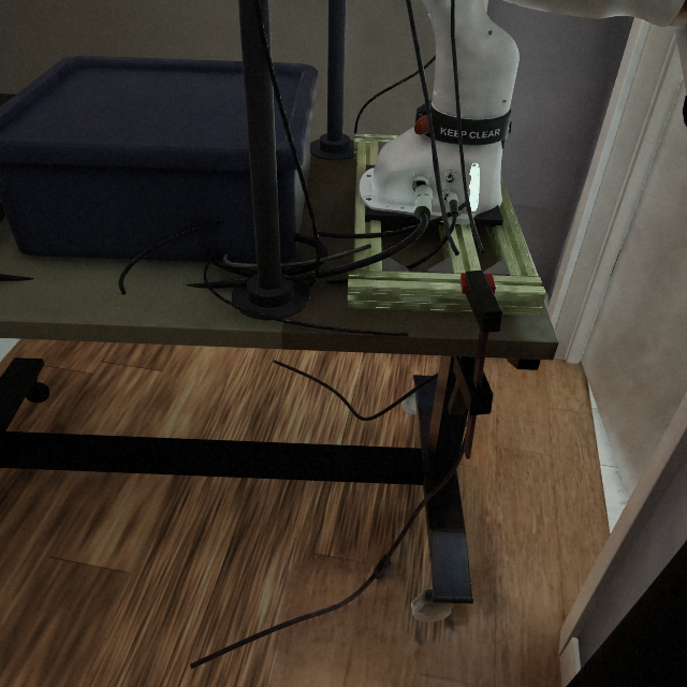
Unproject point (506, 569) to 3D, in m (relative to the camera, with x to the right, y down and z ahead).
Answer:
(0.348, 0.484, 1.346)

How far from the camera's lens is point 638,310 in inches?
58.29

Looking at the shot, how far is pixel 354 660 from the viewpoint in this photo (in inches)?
47.01

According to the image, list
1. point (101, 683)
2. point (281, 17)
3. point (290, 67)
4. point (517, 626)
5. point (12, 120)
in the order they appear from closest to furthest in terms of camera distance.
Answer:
point (12, 120)
point (290, 67)
point (101, 683)
point (517, 626)
point (281, 17)

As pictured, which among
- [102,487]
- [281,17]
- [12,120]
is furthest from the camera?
[281,17]

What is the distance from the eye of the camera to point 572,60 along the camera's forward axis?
152.3cm

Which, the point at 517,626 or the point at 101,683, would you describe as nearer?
the point at 101,683

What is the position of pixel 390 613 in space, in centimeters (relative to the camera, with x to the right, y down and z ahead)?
(9.4, 54.3, 126.6)

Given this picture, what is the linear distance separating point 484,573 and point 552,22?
1.27m

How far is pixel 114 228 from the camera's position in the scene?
860 millimetres

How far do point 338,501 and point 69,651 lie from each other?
61.6cm

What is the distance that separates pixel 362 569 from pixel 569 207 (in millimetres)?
1137

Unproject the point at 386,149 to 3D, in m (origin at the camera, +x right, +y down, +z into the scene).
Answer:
(0.065, -0.290, 0.943)

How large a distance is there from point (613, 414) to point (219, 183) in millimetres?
1210

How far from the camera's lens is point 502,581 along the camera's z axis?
132.5cm

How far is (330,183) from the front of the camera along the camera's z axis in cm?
110.1

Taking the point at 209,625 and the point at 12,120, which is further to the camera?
the point at 209,625

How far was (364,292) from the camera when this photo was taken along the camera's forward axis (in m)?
0.80

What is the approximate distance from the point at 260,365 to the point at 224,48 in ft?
2.82

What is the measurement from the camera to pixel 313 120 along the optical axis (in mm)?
1752

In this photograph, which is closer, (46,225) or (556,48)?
(46,225)

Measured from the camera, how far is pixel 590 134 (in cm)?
163.0

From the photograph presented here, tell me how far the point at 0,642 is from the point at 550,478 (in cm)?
123.0
